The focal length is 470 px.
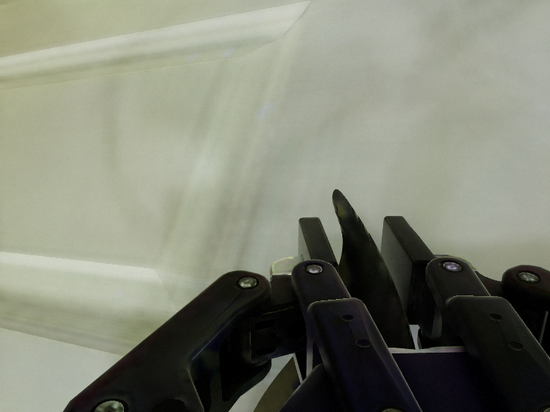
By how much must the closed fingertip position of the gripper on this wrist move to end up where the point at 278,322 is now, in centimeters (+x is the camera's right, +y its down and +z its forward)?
(-2.6, 1.6, -5.4)

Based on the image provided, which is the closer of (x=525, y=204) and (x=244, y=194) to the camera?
(x=525, y=204)

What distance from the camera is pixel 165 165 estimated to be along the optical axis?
0.300 metres

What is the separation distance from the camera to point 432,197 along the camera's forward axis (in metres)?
0.217

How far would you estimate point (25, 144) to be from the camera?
0.378 m

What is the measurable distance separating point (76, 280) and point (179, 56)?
0.187 metres

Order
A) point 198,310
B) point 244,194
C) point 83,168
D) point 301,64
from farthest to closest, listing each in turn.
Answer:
1. point 83,168
2. point 301,64
3. point 244,194
4. point 198,310

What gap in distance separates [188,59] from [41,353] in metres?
0.224

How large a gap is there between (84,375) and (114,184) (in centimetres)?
12.1

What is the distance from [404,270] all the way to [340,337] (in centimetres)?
6.0

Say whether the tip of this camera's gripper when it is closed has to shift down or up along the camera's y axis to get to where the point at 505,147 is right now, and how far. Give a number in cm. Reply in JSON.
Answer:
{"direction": "up", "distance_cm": 4.0}

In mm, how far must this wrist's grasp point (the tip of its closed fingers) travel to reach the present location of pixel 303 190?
79

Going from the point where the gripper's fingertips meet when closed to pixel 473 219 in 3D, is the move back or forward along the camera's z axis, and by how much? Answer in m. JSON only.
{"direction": "forward", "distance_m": 0.031}

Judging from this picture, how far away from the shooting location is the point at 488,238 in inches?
7.77

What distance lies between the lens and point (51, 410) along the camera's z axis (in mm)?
241

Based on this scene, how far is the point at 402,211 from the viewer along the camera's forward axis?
21.9cm

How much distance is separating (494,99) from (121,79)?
272 millimetres

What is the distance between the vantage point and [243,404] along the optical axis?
203 mm

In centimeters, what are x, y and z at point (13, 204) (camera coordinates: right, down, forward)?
(-19.1, -0.1, 34.4)

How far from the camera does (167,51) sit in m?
0.380

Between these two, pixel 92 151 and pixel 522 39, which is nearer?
pixel 522 39

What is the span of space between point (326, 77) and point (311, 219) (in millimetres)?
144

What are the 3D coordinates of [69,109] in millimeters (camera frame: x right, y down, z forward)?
(-166, -78, 379)

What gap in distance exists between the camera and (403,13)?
28.3 cm

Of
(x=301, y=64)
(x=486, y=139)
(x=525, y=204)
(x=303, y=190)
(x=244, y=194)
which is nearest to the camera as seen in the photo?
(x=525, y=204)

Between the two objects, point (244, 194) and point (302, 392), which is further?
point (244, 194)

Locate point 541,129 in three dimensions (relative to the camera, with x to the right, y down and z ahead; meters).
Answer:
(0.120, -0.035, 0.212)
